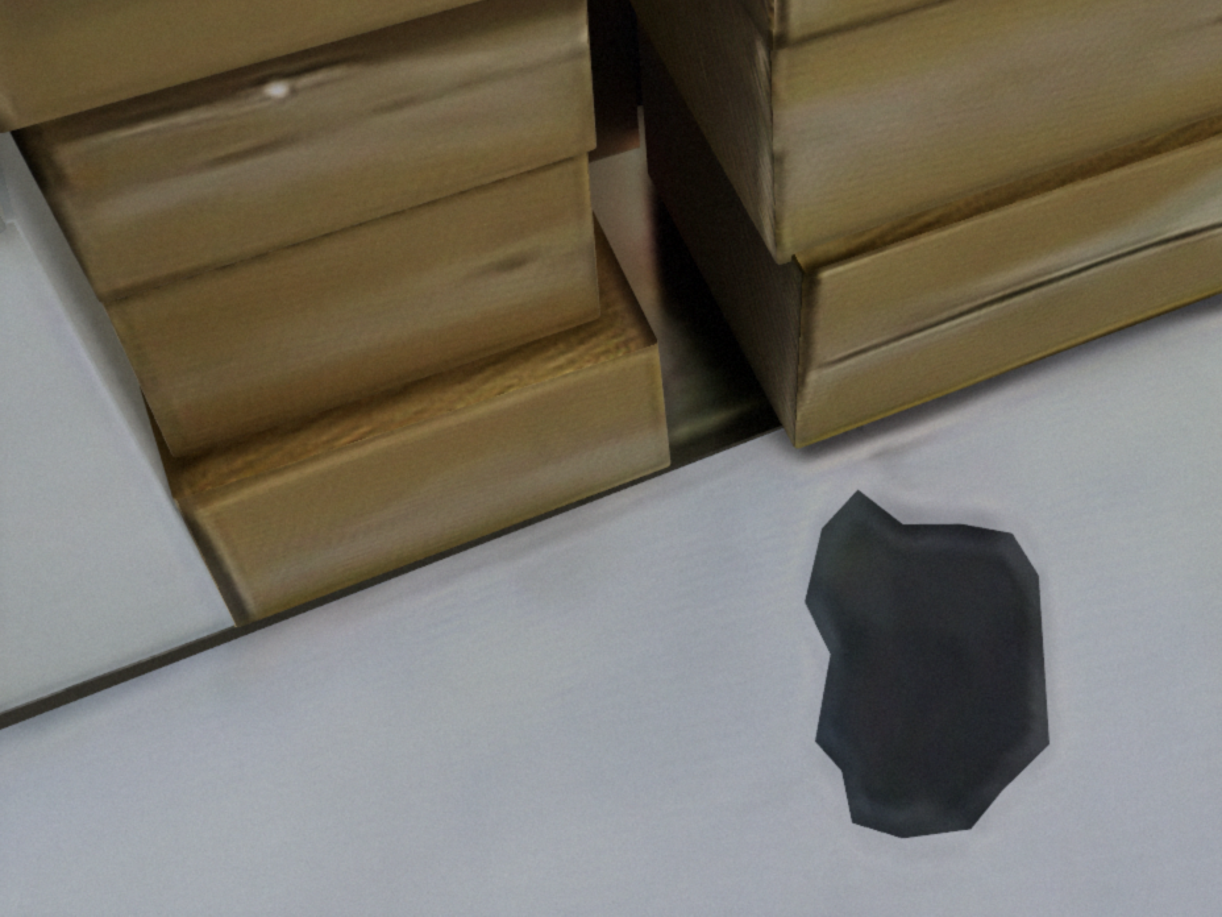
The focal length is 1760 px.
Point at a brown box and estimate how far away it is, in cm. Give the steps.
Location: (470, 463)
Opposite edges: (180, 513), (652, 330)
Apparent size = √((652 - 180)² + (513 - 330)²) = 506 px
True size ≈ 14.4 cm
Distance = focal length × true size / apparent size = 1760 × 14.4 / 506 = 50.1 cm
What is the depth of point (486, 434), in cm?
53.3
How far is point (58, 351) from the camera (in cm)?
42.1
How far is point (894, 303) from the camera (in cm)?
55.9
